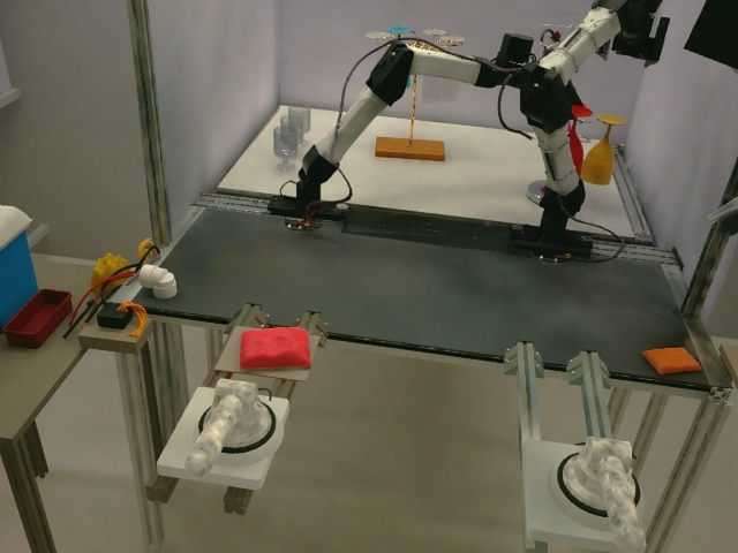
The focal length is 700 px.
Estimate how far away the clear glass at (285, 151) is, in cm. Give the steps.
Actual size: about 12.9 cm
Edges: (285, 125), (285, 171)
Size in pixels = 171 - 125 = 46 px
Distance = focal length * actual size / size in pixels = 700 * 12.9 / 46 = 196.3 cm
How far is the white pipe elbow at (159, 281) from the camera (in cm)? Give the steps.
Actual size: about 8.2 cm
Edges: (141, 268), (175, 293)
Size in pixels = sqrt((175 - 141)^2 + (293 - 268)^2) = 42 px
Distance = focal length * actual size / size in pixels = 700 * 8.2 / 42 = 136.7 cm
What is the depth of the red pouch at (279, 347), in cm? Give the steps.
Actual size: about 12.1 cm
Edges: (239, 349), (308, 346)
Size in pixels = sqrt((308 - 239)^2 + (349 - 346)^2) = 69 px
Distance = focal length * actual size / size in pixels = 700 * 12.1 / 69 = 122.8 cm
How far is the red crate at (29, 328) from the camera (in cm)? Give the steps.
Actual size: about 15.6 cm
Edges: (12, 346), (65, 291)
Size in pixels = sqrt((65 - 12)^2 + (346 - 291)^2) = 76 px
Distance = focal length * actual size / size in pixels = 700 * 15.6 / 76 = 143.7 cm
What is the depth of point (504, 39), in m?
1.684
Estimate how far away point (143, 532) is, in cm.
175.6
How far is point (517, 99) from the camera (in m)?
2.341
